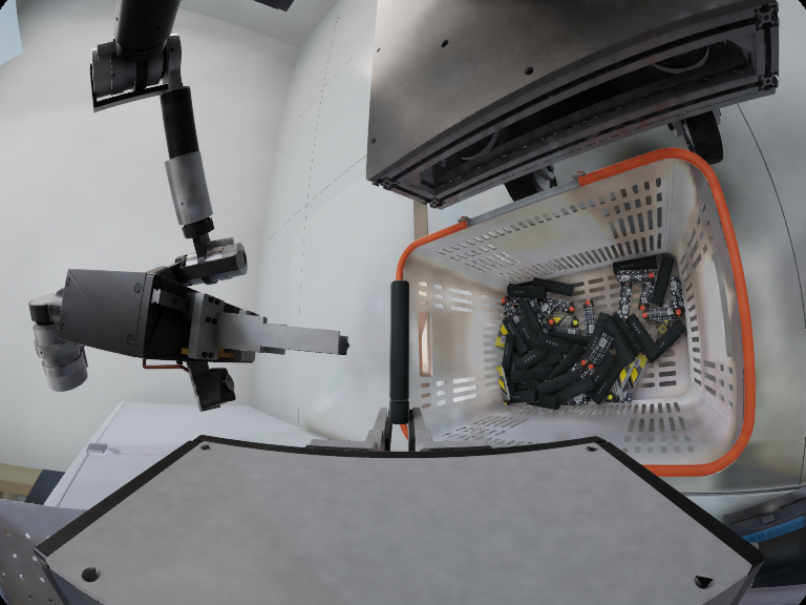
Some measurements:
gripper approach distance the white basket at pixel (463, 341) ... 41.3 cm
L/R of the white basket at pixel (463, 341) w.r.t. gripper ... Right
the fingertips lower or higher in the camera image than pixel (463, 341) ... Lower
